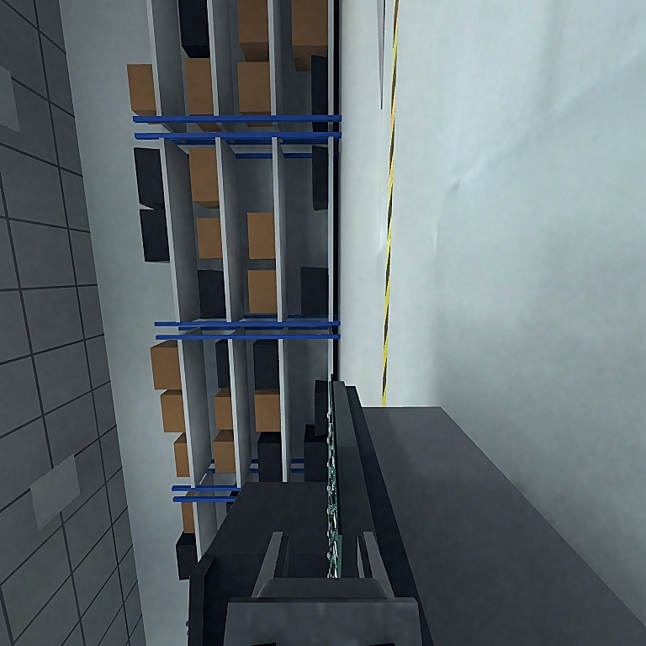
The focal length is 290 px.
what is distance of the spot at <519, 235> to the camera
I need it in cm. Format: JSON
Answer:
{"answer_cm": 26}
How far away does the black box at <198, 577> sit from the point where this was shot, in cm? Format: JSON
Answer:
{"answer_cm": 61}
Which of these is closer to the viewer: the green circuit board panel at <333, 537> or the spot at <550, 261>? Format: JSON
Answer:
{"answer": "green circuit board panel at <333, 537>"}
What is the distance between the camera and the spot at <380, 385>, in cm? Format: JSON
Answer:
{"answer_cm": 89}
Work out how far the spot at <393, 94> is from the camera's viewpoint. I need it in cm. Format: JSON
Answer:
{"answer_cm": 72}
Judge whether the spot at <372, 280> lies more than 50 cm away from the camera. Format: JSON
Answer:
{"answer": true}
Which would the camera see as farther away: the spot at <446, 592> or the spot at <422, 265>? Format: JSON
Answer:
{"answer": "spot at <422, 265>"}
